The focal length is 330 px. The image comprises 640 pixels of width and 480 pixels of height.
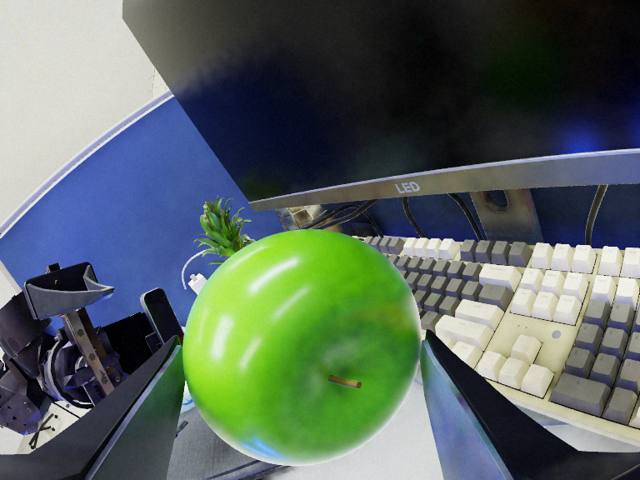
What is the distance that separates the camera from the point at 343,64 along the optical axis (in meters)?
0.18

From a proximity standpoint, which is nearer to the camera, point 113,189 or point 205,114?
point 205,114

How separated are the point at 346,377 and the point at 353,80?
0.534ft

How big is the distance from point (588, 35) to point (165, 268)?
69.6 cm

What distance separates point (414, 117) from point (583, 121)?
0.300 feet

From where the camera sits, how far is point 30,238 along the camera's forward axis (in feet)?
1.57

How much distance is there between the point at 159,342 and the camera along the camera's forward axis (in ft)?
0.89

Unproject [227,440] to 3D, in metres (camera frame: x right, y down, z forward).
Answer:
(-0.026, 0.056, 0.079)

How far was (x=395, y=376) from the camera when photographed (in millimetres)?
92

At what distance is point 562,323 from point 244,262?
230mm

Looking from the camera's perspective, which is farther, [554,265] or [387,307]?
[554,265]

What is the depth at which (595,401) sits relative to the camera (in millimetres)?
126

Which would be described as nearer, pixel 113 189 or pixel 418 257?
pixel 418 257

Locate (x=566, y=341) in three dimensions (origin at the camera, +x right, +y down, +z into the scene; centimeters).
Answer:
(16.7, 6.9, 17.6)

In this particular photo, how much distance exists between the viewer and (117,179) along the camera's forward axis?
22.18 inches

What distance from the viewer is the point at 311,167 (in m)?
0.28

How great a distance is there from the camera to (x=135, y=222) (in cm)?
58.8

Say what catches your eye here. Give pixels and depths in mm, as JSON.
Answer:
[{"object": "pineapple", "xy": [232, 241], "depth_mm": 491}, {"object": "green apple", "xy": [289, 357], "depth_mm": 74}]
